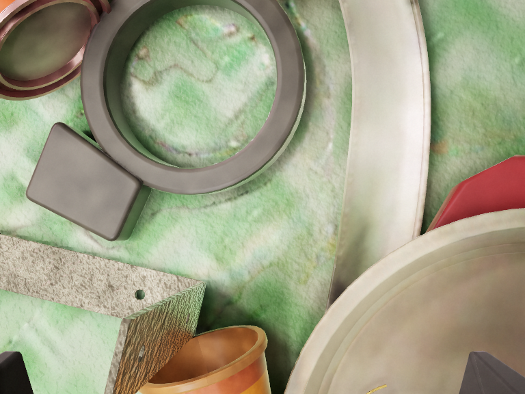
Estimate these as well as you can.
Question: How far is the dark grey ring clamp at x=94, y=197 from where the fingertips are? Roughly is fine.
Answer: About 6 in straight-line.

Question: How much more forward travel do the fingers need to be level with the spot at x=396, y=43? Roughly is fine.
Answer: 7 in forward.

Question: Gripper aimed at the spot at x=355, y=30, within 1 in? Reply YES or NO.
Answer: NO

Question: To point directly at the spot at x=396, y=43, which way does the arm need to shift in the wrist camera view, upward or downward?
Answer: Go up to aim at the spot at x=396, y=43.

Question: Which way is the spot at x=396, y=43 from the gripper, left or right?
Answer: I'd say right.

